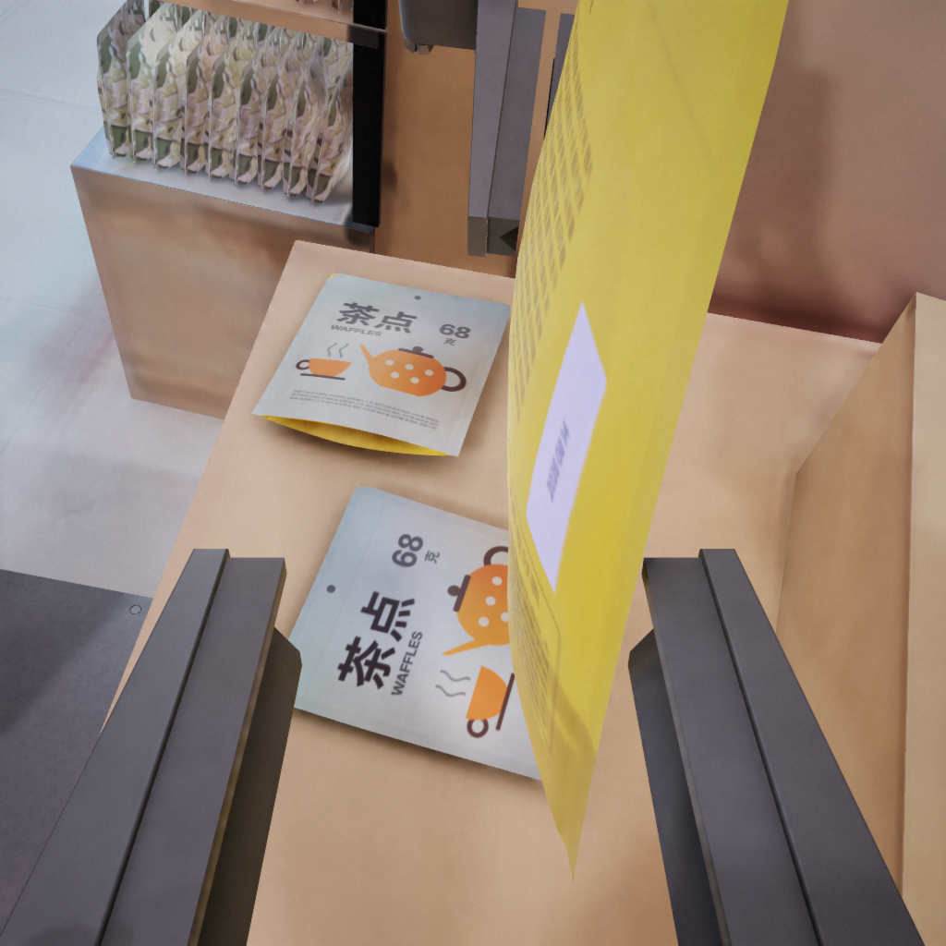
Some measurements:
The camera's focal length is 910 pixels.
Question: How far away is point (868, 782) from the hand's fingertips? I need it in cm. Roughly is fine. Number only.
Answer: 33

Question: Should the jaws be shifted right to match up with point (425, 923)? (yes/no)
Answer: no

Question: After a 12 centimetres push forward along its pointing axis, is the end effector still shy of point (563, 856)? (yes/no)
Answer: yes

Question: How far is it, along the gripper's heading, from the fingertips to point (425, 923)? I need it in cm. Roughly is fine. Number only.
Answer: 15

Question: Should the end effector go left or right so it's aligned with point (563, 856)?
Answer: right

